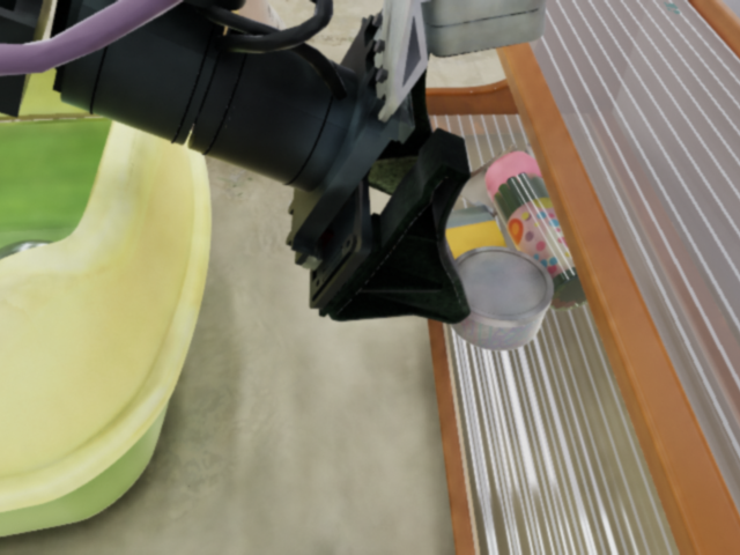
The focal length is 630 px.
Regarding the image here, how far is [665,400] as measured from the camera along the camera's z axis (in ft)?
0.62

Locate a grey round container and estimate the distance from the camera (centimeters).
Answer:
(496, 341), 36.8 centimeters

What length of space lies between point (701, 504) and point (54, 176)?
44.6cm

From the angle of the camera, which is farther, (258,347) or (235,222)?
(235,222)

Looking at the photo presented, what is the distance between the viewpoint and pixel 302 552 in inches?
12.54

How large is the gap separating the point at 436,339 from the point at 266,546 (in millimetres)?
146

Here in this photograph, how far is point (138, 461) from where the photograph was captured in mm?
322

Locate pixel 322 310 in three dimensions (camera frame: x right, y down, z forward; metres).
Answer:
(-0.022, 0.015, 0.285)

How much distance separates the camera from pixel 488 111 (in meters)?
0.55

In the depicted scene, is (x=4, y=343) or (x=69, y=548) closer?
(x=4, y=343)

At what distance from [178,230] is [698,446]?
25.5 cm

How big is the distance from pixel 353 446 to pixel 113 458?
137 millimetres

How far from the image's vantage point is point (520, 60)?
13.05 inches

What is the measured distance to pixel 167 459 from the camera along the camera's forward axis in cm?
35.4

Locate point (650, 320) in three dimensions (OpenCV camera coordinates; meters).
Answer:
(0.093, 0.014, 0.208)

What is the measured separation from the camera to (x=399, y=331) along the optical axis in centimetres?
41.6

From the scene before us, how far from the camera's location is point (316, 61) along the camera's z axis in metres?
0.23

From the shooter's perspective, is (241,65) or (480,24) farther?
(241,65)
